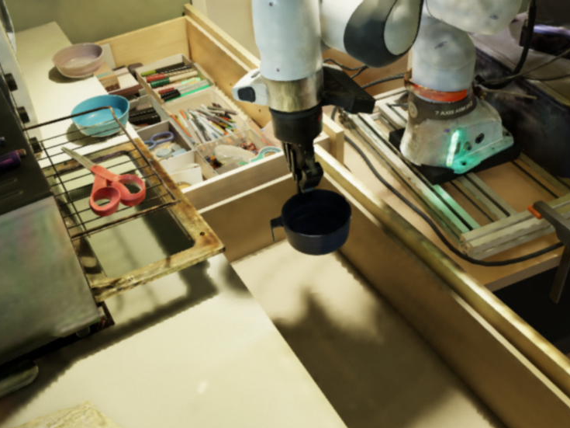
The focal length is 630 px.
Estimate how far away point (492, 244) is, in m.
1.104
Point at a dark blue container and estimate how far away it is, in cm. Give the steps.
Location: (326, 217)
Edge pixels: (277, 216), (349, 226)
Apparent size = √((349 − 277)² + (226 − 216)²) = 73 px
True size ≈ 11.2 cm
Distance from the camera = focal length × true size / apparent size = 630 × 11.2 / 73 = 96.7 cm
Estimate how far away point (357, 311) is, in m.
1.159
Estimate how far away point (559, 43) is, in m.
1.216
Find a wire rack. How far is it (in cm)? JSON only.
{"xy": [144, 211], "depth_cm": 82.2}
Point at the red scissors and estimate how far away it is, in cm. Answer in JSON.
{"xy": [103, 177], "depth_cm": 89.3}
